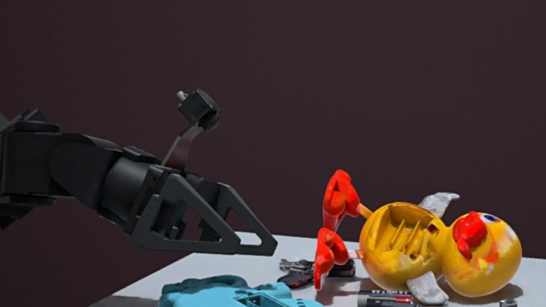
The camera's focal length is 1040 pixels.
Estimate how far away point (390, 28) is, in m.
2.18
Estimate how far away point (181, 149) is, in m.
0.93
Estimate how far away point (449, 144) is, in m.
2.19
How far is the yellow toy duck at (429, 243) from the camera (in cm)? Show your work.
True size ≈ 18.7 cm
Edges: (320, 229), (521, 255)
Size in the image = √((521 - 320)² + (255 - 229)²) = 203 px
Distance = focal length · true size / size in the image = 1040 · 18.7 / 203 = 95.8 cm
